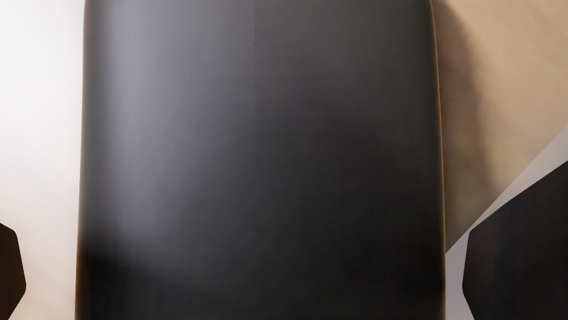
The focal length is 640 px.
Need depth of the spot at (97, 196) from the camera. -> Approx. 105 millimeters.
Depth ordering question: the spot at (166, 203) in front of the spot at (444, 54) relative to the camera? Answer yes or no. -> Yes.
Compute the depth of the spot at (508, 17) in camera coordinates. -> Approx. 140 millimeters.
the spot at (42, 45) vs the spot at (118, 16), which is further away -> The spot at (42, 45).
Say the depth of the spot at (235, 130). -> Approx. 103 millimeters.
